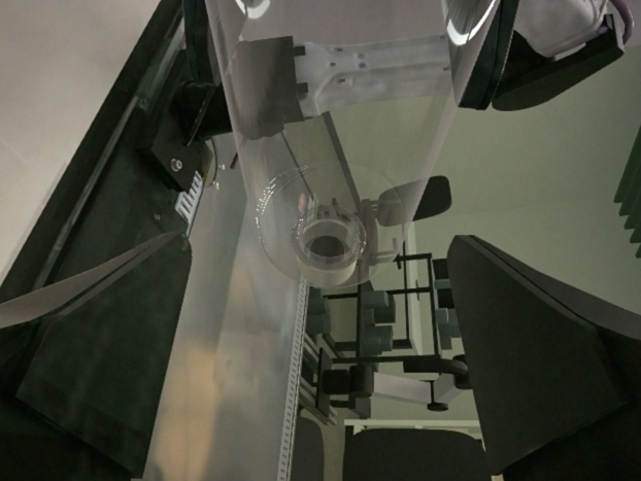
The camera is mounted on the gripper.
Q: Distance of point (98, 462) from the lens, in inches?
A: Approximately 3.8 inches.
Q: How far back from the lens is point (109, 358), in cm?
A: Approximately 9.5 centimetres.
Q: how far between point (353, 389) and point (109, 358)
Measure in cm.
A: Approximately 86.7 centimetres.
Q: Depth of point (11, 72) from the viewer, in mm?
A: Approximately 327 millimetres.
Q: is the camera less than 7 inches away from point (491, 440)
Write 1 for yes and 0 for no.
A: 1
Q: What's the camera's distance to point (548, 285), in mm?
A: Approximately 96 millimetres.
